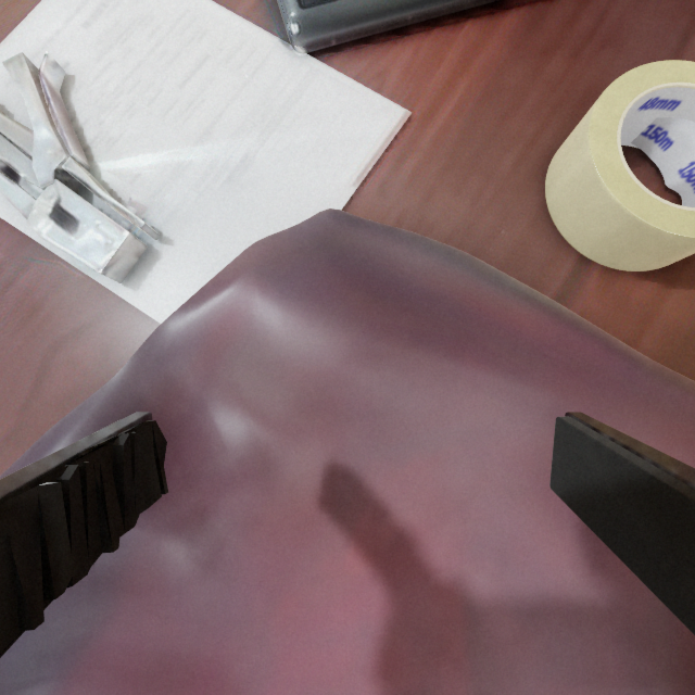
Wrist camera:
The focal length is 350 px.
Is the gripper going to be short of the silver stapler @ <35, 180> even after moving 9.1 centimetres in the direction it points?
Yes.
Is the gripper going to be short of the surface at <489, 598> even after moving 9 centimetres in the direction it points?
No.
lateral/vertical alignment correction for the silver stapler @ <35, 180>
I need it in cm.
20.4 centimetres to the left, 10.9 centimetres up.
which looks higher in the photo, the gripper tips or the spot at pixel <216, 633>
The gripper tips.
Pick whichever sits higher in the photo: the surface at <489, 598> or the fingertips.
The fingertips.
